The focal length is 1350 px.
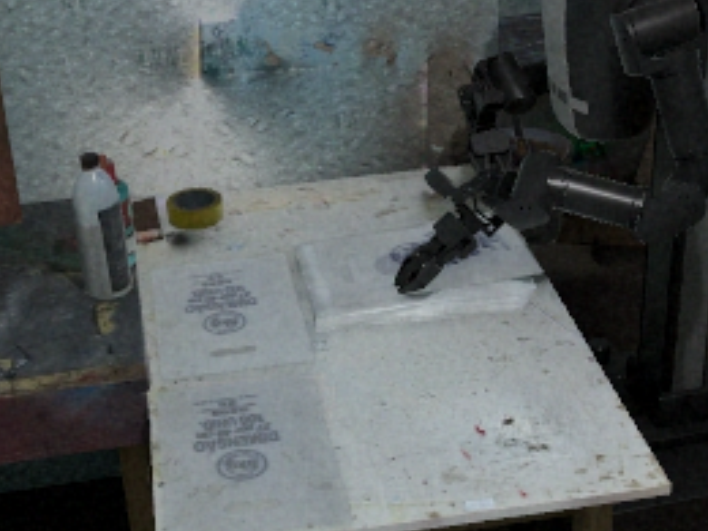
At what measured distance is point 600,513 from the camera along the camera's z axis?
85.34 inches

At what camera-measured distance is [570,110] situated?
8.325 feet

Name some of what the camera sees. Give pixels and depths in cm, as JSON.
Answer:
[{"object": "yellow tape roll", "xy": [200, 200], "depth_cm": 295.7}, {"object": "white printed bag", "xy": [385, 260], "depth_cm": 265.8}]

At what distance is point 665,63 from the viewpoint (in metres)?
2.27

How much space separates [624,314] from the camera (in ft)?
12.93

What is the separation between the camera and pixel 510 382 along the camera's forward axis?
7.662 ft

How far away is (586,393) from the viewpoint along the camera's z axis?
90.47 inches

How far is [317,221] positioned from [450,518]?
1003 mm

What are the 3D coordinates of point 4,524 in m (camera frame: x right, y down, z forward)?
(-0.831, 0.615, 3.219)

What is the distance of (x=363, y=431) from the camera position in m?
2.23

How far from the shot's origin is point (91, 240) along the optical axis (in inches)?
98.96

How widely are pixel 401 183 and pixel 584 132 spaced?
60.0 cm

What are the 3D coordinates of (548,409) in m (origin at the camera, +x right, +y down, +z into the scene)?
(0.326, 0.242, 2.261)
